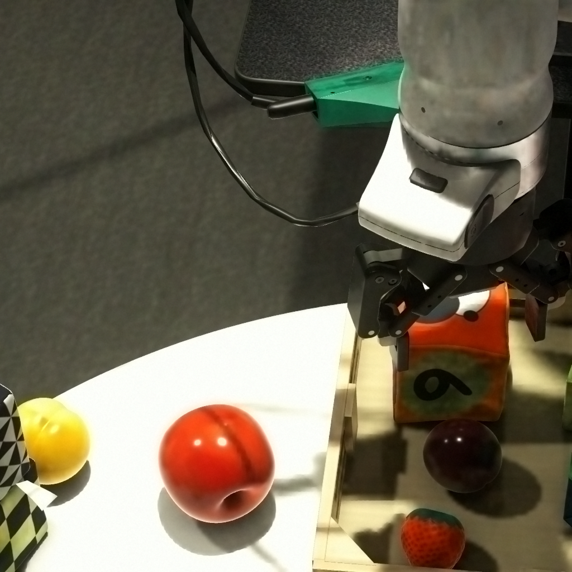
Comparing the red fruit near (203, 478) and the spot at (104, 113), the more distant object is the spot at (104, 113).
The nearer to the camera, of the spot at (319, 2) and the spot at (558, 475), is the spot at (558, 475).
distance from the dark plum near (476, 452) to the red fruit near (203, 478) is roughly eighteen centimetres
